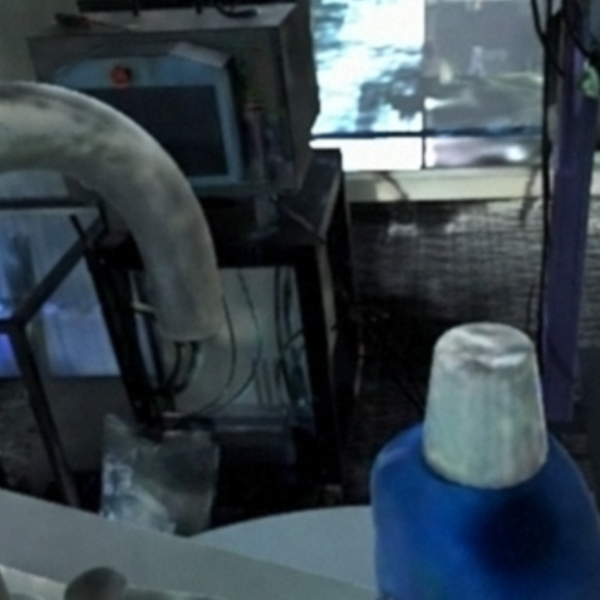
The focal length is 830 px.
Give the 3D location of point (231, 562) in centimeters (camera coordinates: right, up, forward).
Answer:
(-2.3, -9.1, 28.4)

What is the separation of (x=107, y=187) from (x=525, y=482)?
127 millimetres

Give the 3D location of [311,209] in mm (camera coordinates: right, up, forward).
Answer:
(29, 187, 1756)

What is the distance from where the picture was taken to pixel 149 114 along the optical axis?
4.928ft

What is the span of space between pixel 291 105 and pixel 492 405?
149.7 centimetres

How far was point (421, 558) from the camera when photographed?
0.158 m

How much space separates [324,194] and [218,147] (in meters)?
0.371

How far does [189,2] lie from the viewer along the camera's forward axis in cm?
177.2

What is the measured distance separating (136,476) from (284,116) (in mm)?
877

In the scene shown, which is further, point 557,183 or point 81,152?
point 557,183

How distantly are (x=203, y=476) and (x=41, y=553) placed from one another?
1.631 meters

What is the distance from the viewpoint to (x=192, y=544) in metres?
0.295

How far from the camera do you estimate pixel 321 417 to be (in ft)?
5.904

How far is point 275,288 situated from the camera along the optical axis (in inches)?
67.83

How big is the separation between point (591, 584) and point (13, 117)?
0.157 m

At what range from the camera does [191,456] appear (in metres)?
1.892

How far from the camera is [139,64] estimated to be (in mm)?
1464

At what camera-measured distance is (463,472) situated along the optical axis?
153 millimetres

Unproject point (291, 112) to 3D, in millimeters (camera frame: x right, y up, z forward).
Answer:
(-11, 348, 1591)
